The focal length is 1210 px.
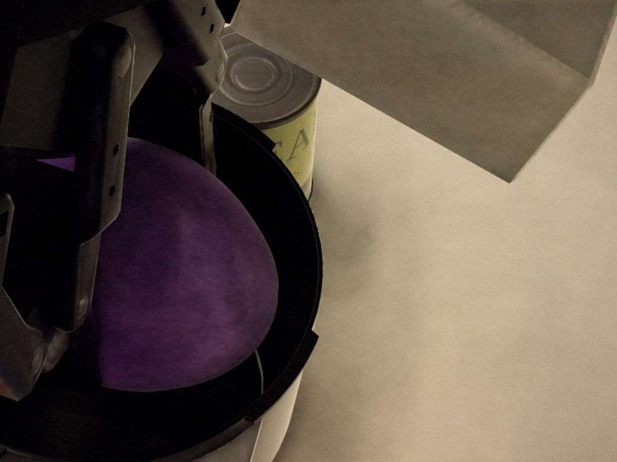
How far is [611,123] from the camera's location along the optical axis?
1.509ft

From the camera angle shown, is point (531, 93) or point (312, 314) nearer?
point (531, 93)

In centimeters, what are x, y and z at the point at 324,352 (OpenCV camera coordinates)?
(0.5, 4.0, 39.9)

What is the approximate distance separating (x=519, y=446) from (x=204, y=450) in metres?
0.13

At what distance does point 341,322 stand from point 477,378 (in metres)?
0.05

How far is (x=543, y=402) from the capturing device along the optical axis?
15.47 inches

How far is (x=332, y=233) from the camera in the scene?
42.6 cm

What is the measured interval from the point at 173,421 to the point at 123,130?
16.3cm

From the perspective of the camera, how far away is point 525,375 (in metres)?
0.40

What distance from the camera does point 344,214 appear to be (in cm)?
43.1

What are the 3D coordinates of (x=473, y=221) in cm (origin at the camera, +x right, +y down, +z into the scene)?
(5.9, -0.4, 43.2)

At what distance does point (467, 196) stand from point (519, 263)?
33mm

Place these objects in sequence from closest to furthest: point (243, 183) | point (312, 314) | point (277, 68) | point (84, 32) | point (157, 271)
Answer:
point (84, 32) → point (157, 271) → point (312, 314) → point (243, 183) → point (277, 68)

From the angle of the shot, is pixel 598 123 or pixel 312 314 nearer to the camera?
pixel 312 314

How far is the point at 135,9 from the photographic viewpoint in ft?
0.77

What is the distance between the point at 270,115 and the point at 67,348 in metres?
0.13

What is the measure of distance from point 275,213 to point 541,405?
113 mm

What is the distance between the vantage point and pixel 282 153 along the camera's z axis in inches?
15.29

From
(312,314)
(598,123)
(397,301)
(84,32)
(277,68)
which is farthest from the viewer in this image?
(598,123)

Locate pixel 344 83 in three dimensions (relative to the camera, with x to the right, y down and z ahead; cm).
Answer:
(0.4, -1.6, 13.4)

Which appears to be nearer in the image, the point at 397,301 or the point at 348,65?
the point at 348,65

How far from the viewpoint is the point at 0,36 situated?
0.19 m

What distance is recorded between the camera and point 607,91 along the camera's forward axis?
46.9 cm
